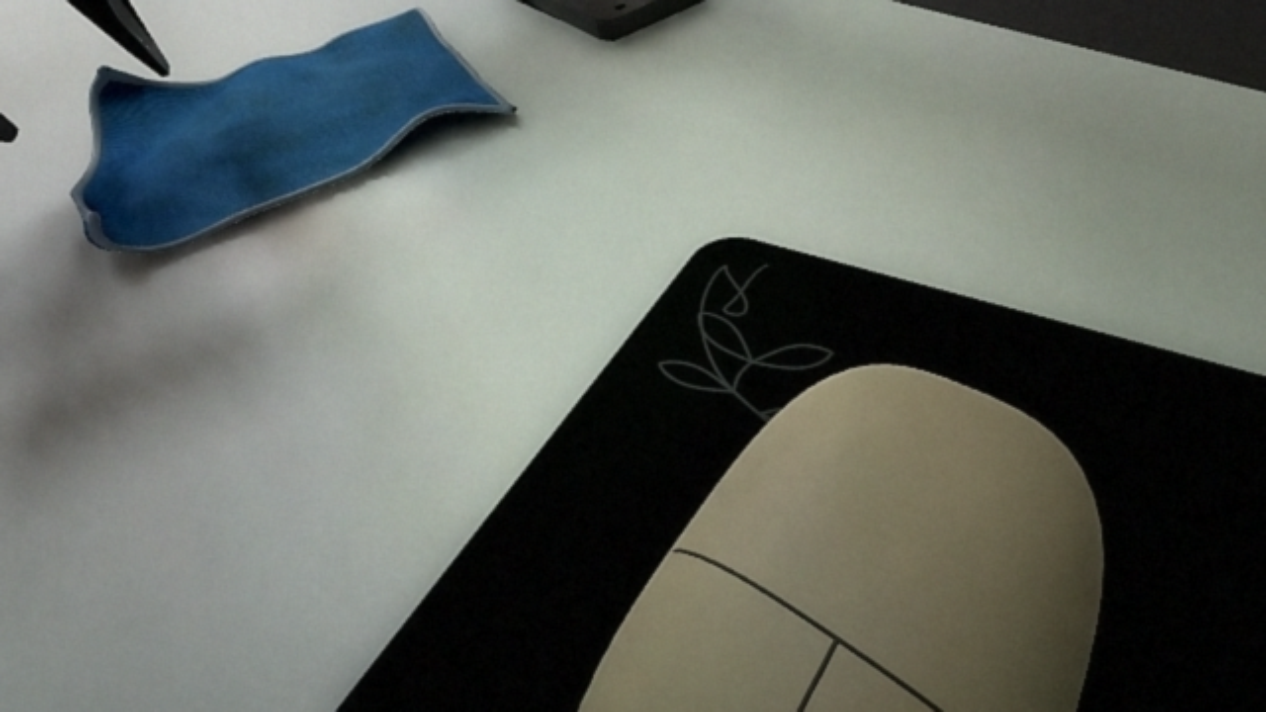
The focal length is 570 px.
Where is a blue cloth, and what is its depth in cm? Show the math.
Position in the image: (198, 175)
Opposite edges: (87, 167), (496, 91)
Apparent size = sqrt((496 - 87)^2 + (167 - 91)^2) = 416 px
True size ≈ 18.8 cm
Depth = focal length * true size / apparent size = 570 * 18.8 / 416 = 25.8 cm
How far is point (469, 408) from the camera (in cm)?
15.0
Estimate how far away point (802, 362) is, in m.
0.14
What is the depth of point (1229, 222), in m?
0.15
